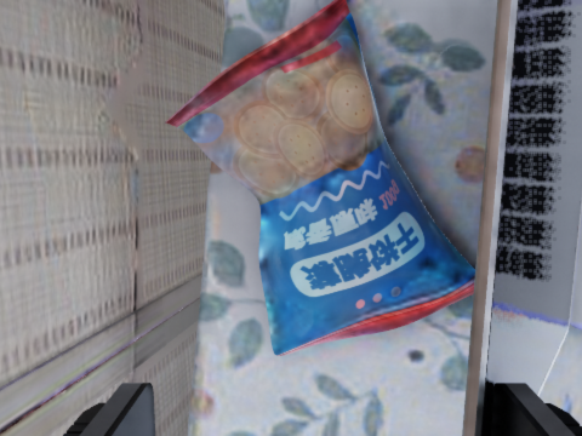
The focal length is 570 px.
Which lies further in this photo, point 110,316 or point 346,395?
point 110,316

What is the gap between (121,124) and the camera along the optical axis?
52.7cm

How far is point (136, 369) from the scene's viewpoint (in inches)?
21.40

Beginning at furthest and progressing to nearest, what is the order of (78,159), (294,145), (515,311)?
1. (78,159)
2. (294,145)
3. (515,311)

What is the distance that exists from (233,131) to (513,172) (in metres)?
0.206

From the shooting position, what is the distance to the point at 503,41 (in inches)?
4.65

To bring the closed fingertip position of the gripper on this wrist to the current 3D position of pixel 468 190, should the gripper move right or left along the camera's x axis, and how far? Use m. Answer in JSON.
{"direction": "right", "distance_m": 0.094}

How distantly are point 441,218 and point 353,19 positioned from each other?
0.124 m

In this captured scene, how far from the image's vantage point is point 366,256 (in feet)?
0.992

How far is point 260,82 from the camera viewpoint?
0.321 m

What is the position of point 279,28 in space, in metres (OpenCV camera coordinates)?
(-0.007, -0.113, 0.339)

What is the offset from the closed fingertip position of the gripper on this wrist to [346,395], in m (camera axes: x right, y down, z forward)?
(0.027, 0.061, 0.207)

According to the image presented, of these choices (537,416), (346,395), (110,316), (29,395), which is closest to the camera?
(537,416)

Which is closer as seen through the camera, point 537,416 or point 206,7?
point 537,416

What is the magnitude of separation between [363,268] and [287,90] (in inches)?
4.18

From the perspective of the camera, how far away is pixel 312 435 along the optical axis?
0.363 m

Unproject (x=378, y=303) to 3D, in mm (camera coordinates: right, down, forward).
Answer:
(50, 48, 320)

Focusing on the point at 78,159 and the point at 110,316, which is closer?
the point at 78,159

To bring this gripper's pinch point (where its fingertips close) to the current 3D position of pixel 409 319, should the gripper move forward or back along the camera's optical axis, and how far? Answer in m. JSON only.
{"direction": "forward", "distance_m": 0.178}

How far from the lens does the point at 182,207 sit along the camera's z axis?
0.664m

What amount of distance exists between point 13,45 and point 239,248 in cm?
20.9

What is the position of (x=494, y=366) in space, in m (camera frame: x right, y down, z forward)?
(0.049, 0.036, 0.137)

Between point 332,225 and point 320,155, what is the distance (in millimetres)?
38

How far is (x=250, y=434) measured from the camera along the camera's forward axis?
37.2 centimetres

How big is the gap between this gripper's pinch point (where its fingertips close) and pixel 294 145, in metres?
0.179

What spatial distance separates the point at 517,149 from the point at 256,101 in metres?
0.204

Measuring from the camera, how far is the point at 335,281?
12.10 inches
